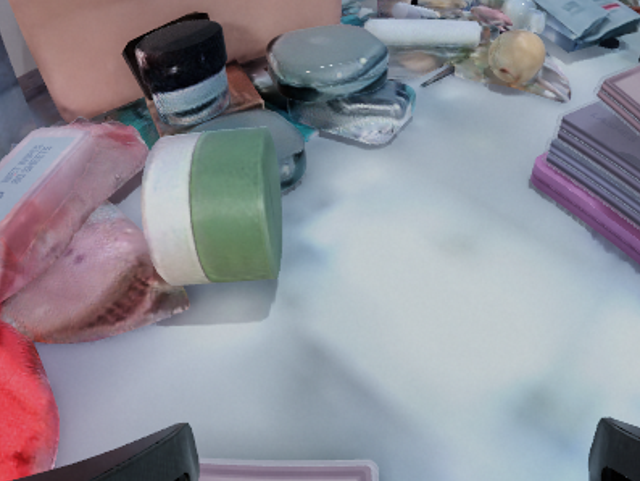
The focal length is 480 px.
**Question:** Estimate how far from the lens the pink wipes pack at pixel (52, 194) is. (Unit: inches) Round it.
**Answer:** ~9 in

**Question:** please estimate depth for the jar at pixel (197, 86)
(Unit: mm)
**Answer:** ~273 mm

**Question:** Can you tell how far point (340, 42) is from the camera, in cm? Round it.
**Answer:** ~30 cm

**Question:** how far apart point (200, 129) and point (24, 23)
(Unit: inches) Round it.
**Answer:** ~6 in

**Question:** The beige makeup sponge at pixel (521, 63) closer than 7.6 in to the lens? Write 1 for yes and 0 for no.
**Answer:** 0

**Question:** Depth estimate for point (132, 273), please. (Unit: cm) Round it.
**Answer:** ~22 cm

